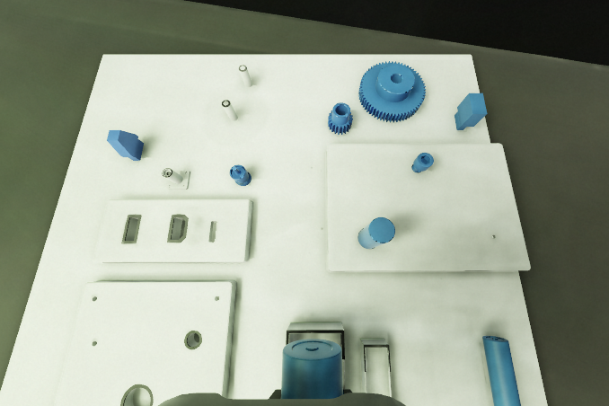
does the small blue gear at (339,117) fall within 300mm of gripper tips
Yep.
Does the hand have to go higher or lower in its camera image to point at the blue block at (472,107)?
Up.
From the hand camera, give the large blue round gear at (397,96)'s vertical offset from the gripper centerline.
Up 202mm.
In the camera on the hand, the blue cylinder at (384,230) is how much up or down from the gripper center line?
Up 90mm.
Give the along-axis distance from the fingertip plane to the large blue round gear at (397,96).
84mm.
